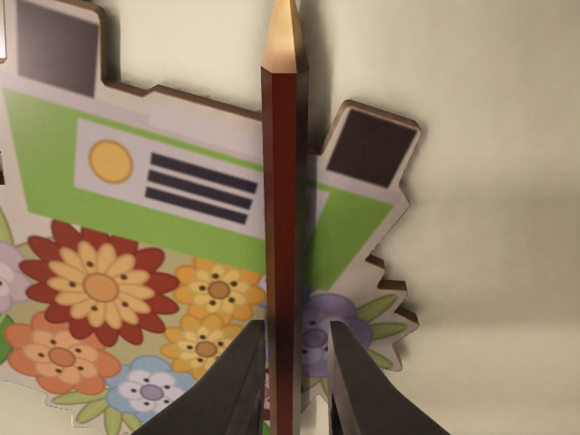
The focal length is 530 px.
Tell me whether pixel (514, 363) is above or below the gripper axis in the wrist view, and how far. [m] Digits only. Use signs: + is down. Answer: 0.014
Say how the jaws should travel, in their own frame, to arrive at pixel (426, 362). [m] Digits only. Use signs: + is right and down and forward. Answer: [0.032, 0.014, 0.010]
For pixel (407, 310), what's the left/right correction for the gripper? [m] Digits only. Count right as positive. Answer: 0.025
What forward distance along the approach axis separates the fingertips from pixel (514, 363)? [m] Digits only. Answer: 0.010
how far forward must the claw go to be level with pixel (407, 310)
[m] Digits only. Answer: 0.007
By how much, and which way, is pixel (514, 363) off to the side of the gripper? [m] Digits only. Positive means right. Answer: 0.053
